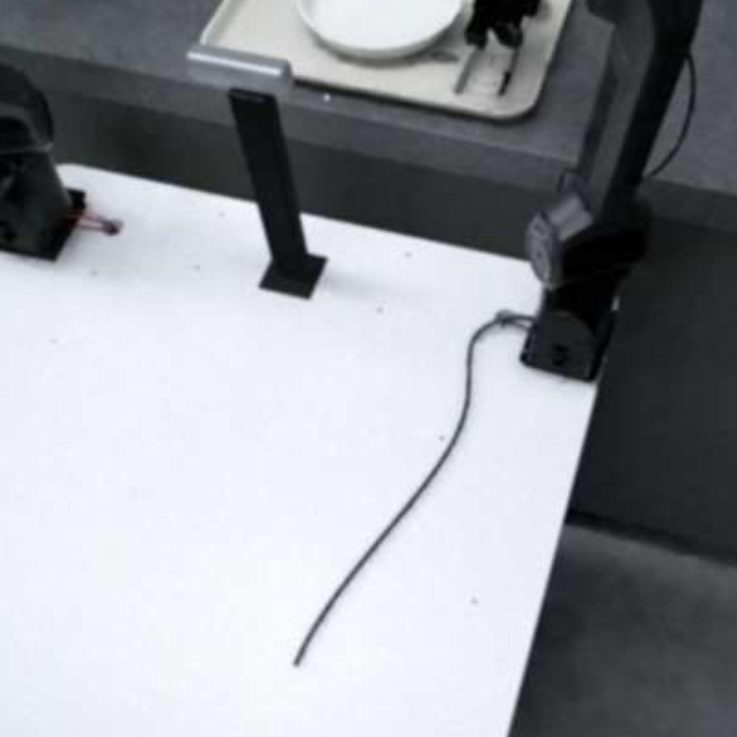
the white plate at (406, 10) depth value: 106.4 cm
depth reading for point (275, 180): 84.9 cm
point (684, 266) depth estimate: 102.3 cm
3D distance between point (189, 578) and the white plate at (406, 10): 68.6 cm
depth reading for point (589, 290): 80.4 cm
